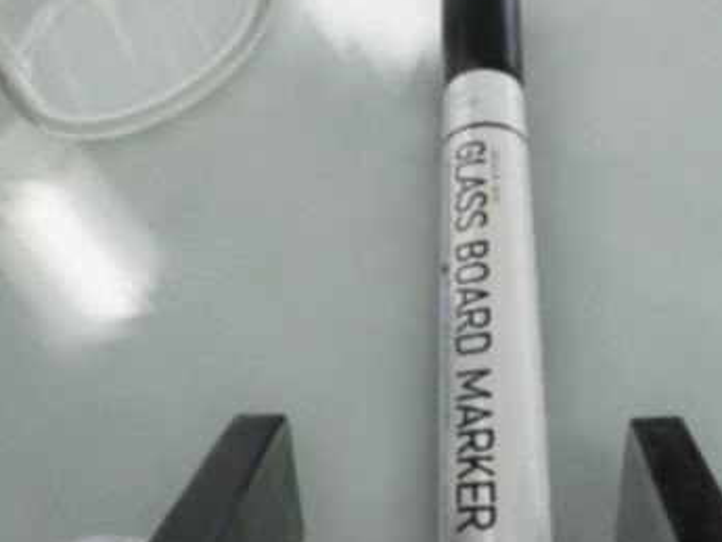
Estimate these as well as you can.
how far away is the clear cup at <84, 1> from the camera in this shot
Use a full sentence. The photo places the clear cup at <84, 1> at a depth of 111 mm.
Which sits closer to the camera, the point at <444, 513> or the point at <492, 11>, in this frame? Use a full sentence. Of the two, the point at <444, 513> and the point at <492, 11>, the one nearest the camera is the point at <444, 513>.
Where along the depth axis is the marker at <499, 526>, counting from the camera? Use a full sentence. The estimated depth of the marker at <499, 526> from the camera is 83 mm.
What is the distance between the camera and the point at <467, 463>? Use a full sentence. By my estimate, the point at <467, 463> is 88 mm from the camera.
What's the z-distance of the point at <505, 490> from the camera? Use a full sentence. From where the picture was taken, the point at <505, 490> is about 85 mm away.
Distance, the point at <241, 497> to the clear cup at <84, 1>? Reply in plain English. Straight-line distance, the point at <241, 497> to the clear cup at <84, 1>: 92 mm.
Estimate depth: the point at <455, 375>. Use a full sentence. The camera sees the point at <455, 375> at a depth of 95 mm.
Quick one: depth of the point at <241, 497>? Tell me briefly. The depth at the point at <241, 497> is 69 mm.
